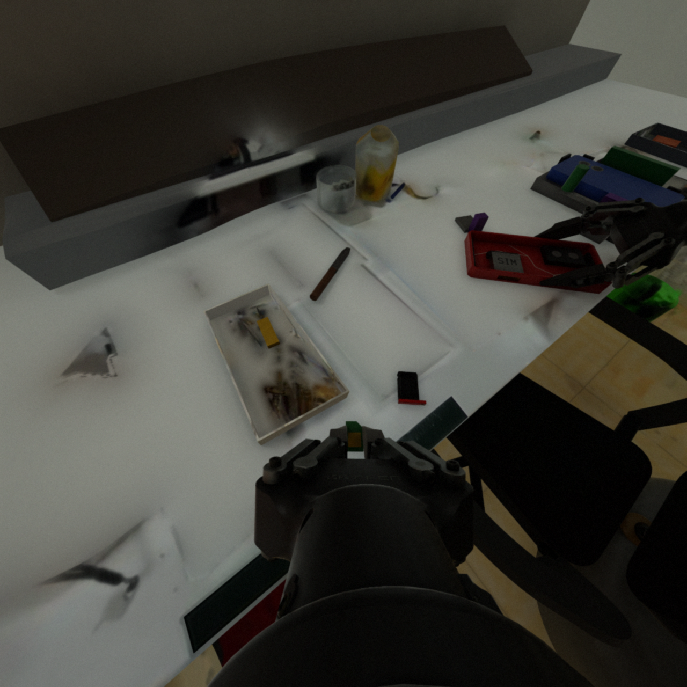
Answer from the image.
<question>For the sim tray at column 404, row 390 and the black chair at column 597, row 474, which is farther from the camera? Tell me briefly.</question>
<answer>the black chair</answer>
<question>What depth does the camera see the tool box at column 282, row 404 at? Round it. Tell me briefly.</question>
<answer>It's about 10 in away.</answer>
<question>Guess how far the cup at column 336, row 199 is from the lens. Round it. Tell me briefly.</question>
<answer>The camera is 16 in from the cup at column 336, row 199.</answer>
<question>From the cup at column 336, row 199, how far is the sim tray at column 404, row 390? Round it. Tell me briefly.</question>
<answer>Roughly 13 in.</answer>
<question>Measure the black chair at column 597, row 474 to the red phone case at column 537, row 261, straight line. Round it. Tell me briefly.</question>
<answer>About 20 in, straight-line.</answer>
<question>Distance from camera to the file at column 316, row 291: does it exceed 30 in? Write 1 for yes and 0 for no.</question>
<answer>0</answer>
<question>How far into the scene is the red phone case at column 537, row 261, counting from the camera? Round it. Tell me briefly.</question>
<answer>Maybe 14 in.</answer>
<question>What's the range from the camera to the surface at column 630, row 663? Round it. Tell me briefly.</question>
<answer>Close to 18 in.</answer>
